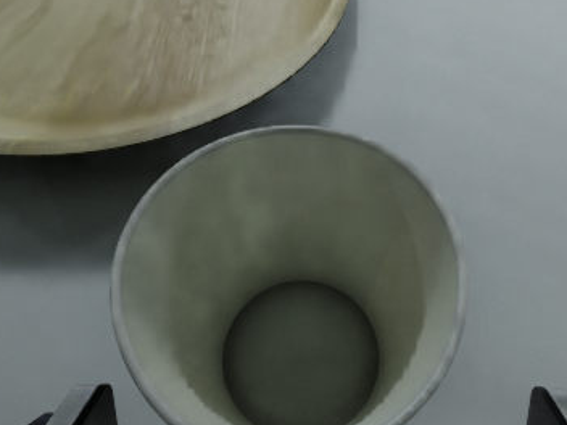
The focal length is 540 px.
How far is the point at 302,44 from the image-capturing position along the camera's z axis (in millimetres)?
244

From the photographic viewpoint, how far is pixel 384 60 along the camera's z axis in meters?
0.263

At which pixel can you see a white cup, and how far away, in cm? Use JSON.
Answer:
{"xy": [279, 234], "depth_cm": 17.7}

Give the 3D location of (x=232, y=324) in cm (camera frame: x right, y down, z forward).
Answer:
(-1.8, 4.0, 20.0)

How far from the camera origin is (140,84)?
10.03 inches

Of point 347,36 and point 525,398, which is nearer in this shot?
point 525,398

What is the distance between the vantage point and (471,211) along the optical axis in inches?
8.75

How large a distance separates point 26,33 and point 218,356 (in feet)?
0.639

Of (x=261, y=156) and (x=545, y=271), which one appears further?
(x=545, y=271)

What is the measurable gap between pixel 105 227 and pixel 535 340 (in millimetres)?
174

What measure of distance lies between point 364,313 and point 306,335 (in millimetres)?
23

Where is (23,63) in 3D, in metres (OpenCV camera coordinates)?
(-0.122, -0.071, 0.265)

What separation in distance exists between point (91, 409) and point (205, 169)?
0.061m

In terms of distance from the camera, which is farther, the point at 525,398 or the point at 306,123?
the point at 306,123

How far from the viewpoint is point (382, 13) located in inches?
10.95

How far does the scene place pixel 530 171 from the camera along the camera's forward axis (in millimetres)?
229

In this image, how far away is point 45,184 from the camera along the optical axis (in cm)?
24.0

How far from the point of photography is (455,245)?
0.119 metres
